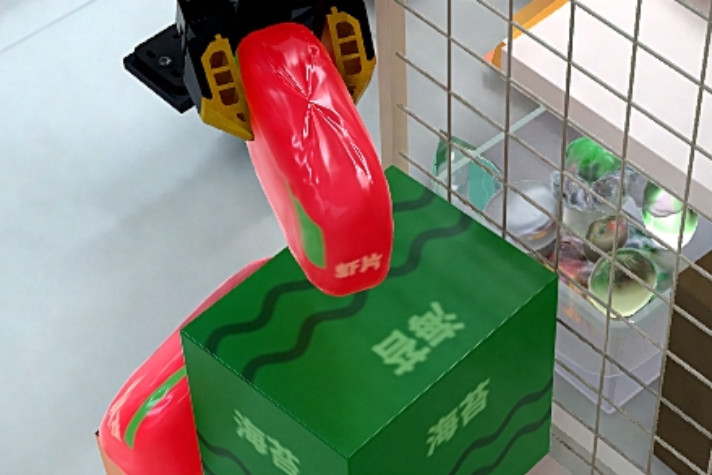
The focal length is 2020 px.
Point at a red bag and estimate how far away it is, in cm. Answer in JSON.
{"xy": [317, 135], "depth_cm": 119.1}
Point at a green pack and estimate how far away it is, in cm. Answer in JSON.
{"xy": [318, 388], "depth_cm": 127.4}
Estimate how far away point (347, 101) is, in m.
1.218
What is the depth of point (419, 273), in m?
1.338
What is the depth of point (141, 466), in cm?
140.2
